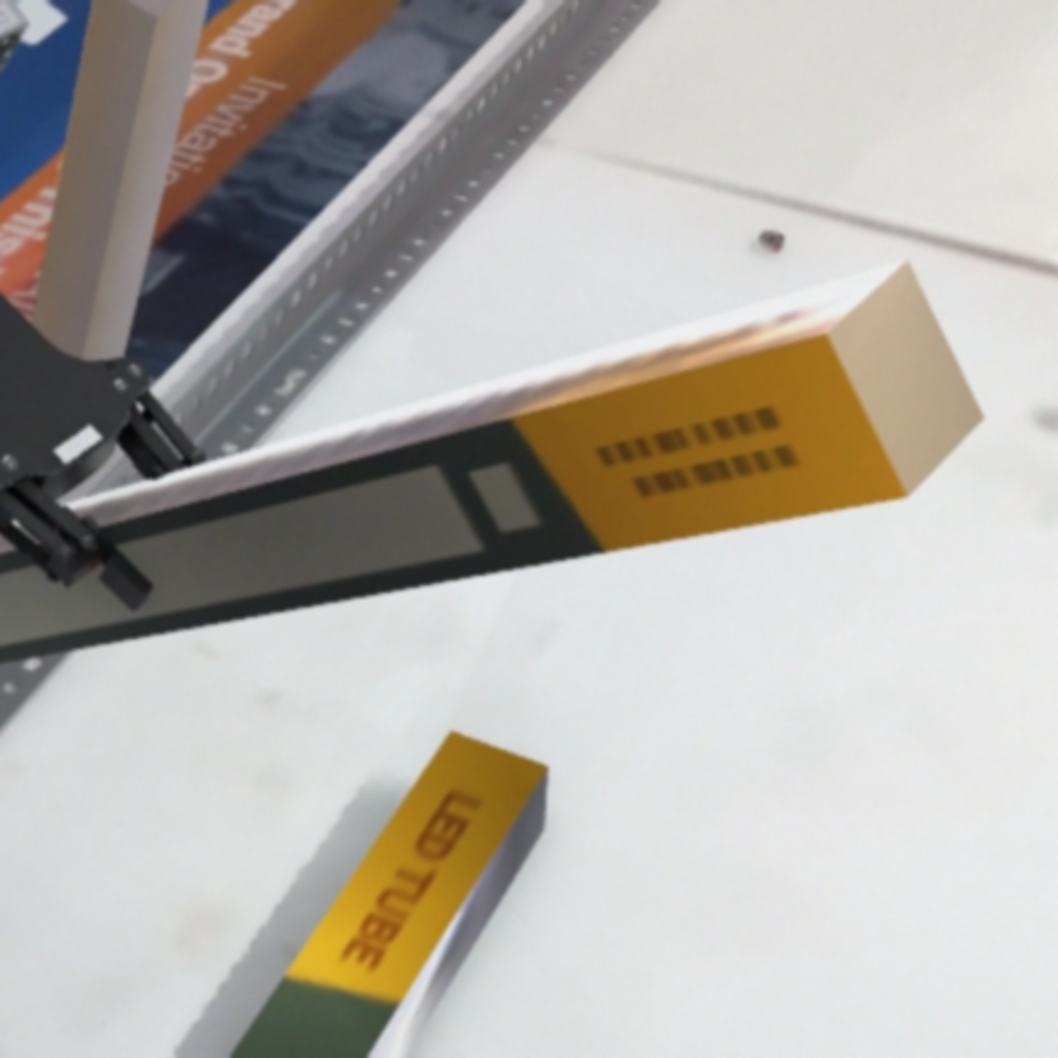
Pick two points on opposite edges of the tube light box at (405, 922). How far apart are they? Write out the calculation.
Real size ≈ 6.2 cm
Endpoints: (348, 883), (463, 962)
Size in the image = √((463 − 348)² + (962 − 883)²) = 140 px
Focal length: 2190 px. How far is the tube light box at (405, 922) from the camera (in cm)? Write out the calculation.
Depth = focal length × real size ÷ size in the image = 2190 × 6.2 ÷ 140 = 97.0 cm
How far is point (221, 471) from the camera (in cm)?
80.0
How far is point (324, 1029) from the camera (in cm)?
87.0
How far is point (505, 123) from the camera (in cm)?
147.6
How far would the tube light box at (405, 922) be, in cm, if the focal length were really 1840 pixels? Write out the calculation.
Depth = focal length × real size ÷ size in the image = 1840 × 6.2 ÷ 140 = 81.5 cm
